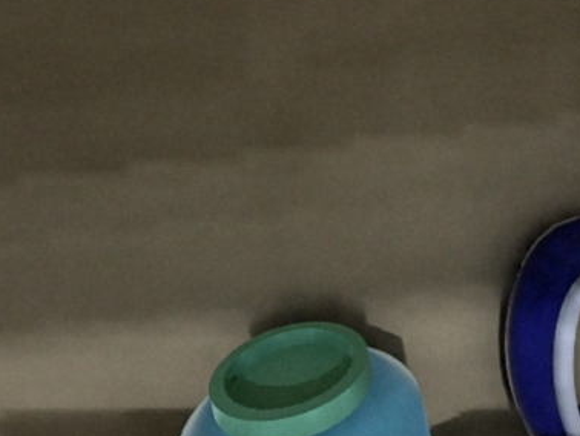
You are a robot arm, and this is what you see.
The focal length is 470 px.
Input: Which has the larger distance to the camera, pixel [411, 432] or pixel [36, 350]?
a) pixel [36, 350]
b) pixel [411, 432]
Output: a) pixel [36, 350]
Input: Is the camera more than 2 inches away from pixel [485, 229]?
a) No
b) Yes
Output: b) Yes
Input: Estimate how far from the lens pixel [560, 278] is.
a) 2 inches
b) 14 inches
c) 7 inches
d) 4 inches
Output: d) 4 inches
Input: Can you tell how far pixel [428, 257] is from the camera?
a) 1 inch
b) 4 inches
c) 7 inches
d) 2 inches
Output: b) 4 inches
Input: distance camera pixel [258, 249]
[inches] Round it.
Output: 4 inches
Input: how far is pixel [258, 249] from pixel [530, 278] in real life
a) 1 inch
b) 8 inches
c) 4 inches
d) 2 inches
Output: d) 2 inches
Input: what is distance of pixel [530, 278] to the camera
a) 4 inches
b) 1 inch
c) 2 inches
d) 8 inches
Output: a) 4 inches
